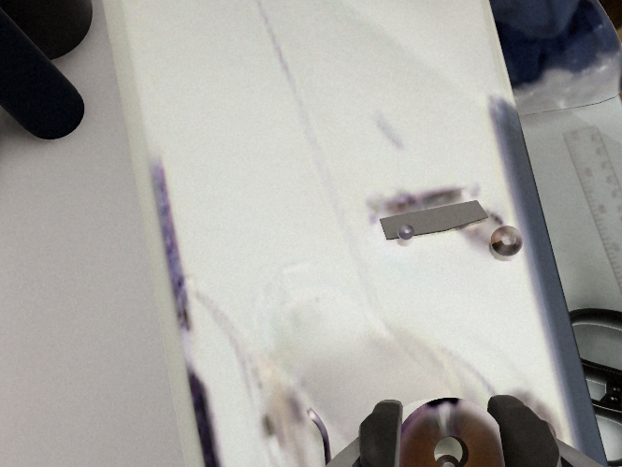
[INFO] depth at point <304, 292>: 15.7 cm
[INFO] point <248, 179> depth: 16.7 cm
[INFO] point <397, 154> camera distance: 16.6 cm
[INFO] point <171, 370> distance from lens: 16.1 cm
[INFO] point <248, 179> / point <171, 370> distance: 5.0 cm
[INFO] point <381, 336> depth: 15.2 cm
